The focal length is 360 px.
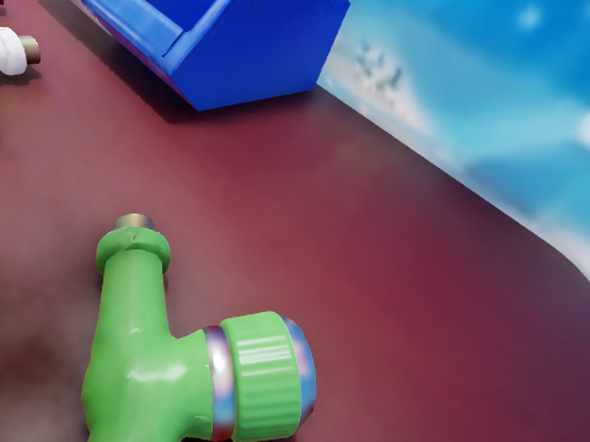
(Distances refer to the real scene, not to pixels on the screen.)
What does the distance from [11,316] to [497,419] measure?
212 mm

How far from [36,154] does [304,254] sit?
0.15m

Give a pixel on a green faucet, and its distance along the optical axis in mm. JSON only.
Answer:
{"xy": [240, 373], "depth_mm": 106}

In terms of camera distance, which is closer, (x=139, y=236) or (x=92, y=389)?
(x=92, y=389)

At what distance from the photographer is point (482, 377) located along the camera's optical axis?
0.630 feet

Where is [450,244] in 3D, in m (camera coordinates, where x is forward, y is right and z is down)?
(0.266, 0.107, 0.017)

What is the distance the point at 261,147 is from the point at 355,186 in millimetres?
75

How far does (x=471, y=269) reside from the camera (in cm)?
25.4

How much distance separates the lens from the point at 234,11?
0.751ft

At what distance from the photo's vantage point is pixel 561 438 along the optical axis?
18.4 centimetres

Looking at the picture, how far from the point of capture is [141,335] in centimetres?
11.1

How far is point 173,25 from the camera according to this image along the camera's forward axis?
231 millimetres

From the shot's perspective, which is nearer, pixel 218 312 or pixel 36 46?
pixel 218 312

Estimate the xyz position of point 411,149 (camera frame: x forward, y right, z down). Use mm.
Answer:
(357, 108, -68)

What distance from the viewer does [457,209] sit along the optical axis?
306mm

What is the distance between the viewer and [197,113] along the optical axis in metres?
0.27

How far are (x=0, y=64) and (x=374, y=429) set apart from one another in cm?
28.0

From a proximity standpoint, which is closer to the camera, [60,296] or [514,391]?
[60,296]
